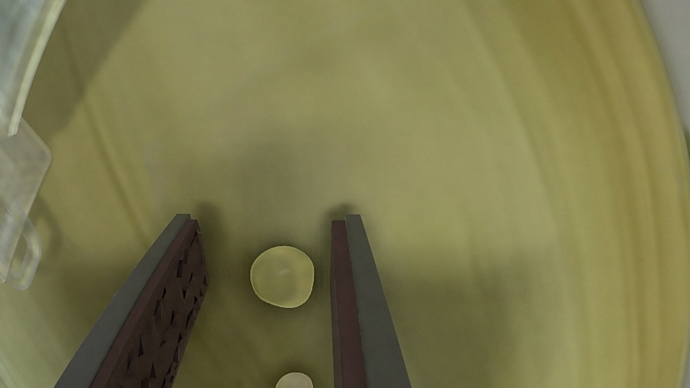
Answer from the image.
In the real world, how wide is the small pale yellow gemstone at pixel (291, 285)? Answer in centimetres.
1.6 cm
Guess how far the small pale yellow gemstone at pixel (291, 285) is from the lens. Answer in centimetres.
8.6 cm
